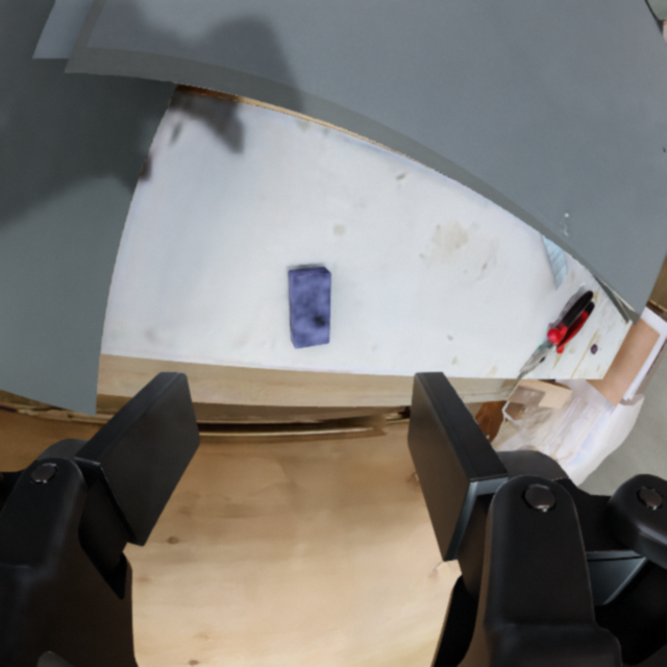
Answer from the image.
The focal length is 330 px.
the spot at pixel (503, 306) observed depth - 0.35m
the spot at pixel (448, 615) observed depth - 0.04m
the spot at pixel (119, 196) observed depth - 0.15m
